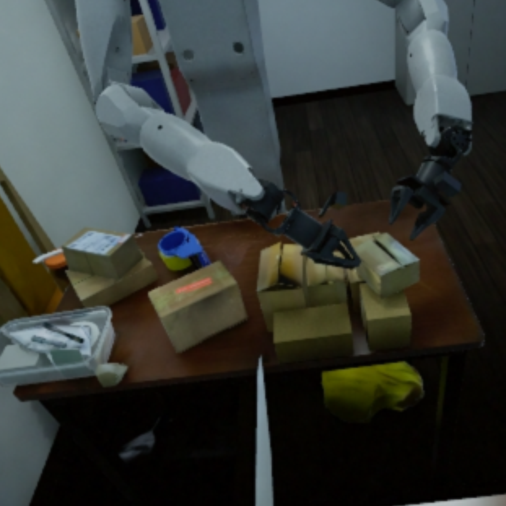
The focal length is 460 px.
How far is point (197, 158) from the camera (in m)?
0.88
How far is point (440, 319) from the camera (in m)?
0.98
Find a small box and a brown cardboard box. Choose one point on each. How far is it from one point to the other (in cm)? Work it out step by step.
Small box: at (394, 311), depth ≈ 88.5 cm
Brown cardboard box: at (209, 298), depth ≈ 96.3 cm
Offset in the image plane ≈ 37.5 cm
Depth offset = 96.3 - 88.5 = 7.8 cm
Total distance = √(offset in the image plane² + depth offset²) = √(37.5² + 7.8²) = 38.3 cm
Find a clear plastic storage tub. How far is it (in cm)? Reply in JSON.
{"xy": [0, 339], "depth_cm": 102.2}
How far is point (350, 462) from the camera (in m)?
1.54
